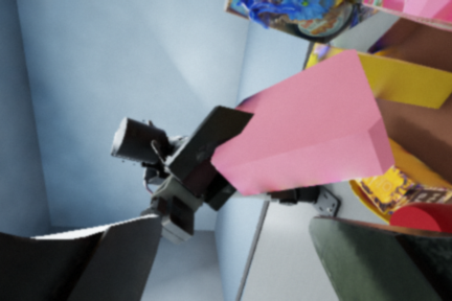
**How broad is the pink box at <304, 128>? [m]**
roughly 0.129 m

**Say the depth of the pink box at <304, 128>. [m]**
roughly 0.160 m

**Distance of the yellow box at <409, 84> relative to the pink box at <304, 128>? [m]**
roughly 0.230 m

